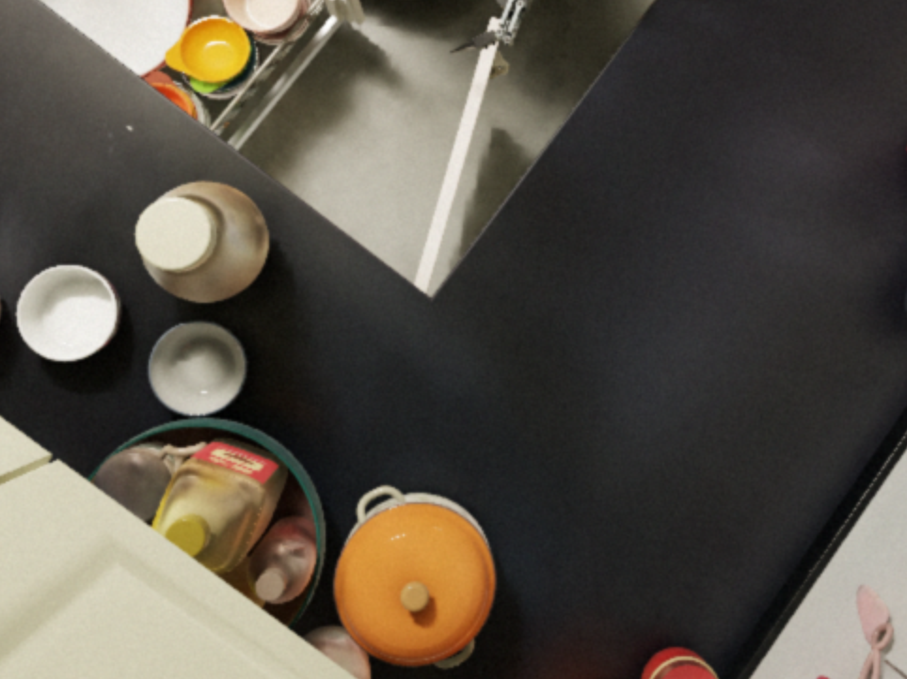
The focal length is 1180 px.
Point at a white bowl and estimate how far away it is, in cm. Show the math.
Location: (49, 322)
Endpoints: (16, 313), (120, 313)
Apparent size = 120 - 16 = 104 px
Physical size ≈ 11.2 cm
Distance from the camera = focal length · physical size / apparent size = 1180 · 11.2 / 104 = 127.1 cm
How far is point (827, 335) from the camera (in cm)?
147.2
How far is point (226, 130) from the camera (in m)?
2.139
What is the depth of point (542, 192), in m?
1.441
